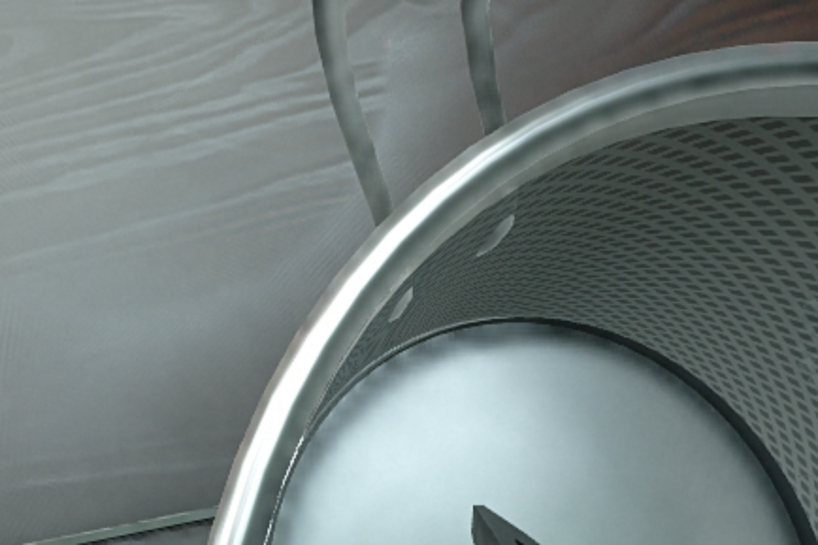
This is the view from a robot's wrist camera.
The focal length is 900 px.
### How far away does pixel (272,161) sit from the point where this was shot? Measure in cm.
35.3

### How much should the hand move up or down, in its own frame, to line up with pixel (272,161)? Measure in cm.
down 1.9

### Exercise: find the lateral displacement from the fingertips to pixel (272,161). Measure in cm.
right 0.2

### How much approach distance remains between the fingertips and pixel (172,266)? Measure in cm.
20.3

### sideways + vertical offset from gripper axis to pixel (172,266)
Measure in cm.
left 3.5; down 5.2

